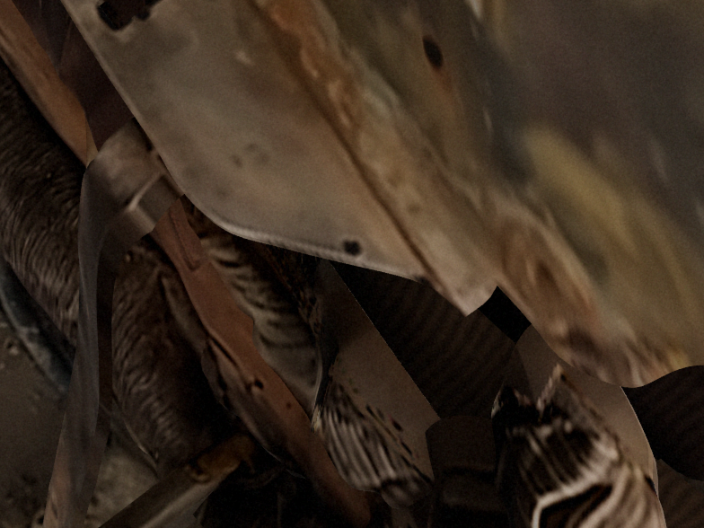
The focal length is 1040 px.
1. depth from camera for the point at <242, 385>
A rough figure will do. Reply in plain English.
Roughly 27 inches from the viewpoint.
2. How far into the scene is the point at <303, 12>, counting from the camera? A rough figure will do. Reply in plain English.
I'd estimate 14 inches.
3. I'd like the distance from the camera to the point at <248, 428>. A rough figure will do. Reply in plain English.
It's 27 inches away.
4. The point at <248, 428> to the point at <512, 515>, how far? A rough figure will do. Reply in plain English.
It comes to 12 inches.
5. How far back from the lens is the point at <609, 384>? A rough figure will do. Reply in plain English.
14 inches or so.
